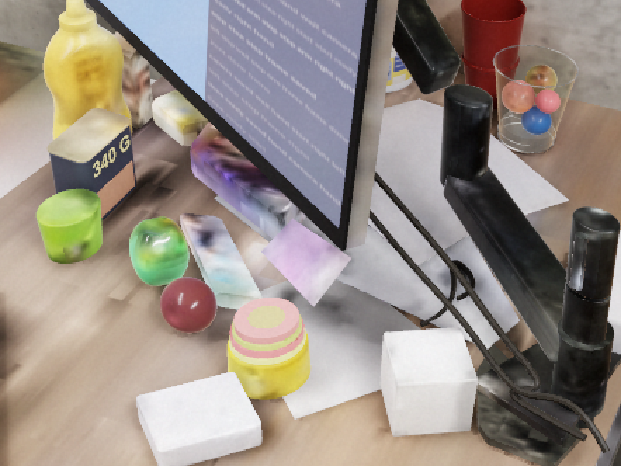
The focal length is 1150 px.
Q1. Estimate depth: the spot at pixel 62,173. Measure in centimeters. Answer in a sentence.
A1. From the lens, the spot at pixel 62,173 is about 122.1 cm away.

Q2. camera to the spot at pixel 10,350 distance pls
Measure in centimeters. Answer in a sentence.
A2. The distance between the camera and the spot at pixel 10,350 comes out to 109.2 cm.

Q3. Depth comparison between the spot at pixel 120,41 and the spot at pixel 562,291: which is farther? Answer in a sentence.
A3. Seen from the camera, of the spot at pixel 120,41 and the spot at pixel 562,291 the further one is the spot at pixel 120,41.

